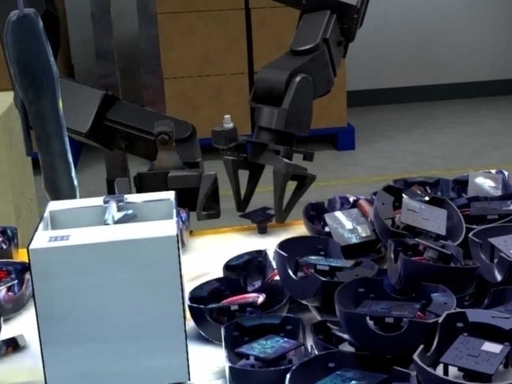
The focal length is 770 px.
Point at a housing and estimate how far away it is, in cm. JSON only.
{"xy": [432, 225], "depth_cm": 84.1}
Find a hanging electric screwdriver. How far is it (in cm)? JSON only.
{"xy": [42, 78], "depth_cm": 77.1}
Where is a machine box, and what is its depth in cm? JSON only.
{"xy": [135, 255], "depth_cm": 64.6}
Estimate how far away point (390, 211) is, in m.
0.83
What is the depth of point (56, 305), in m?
0.65
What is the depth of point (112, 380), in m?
0.67
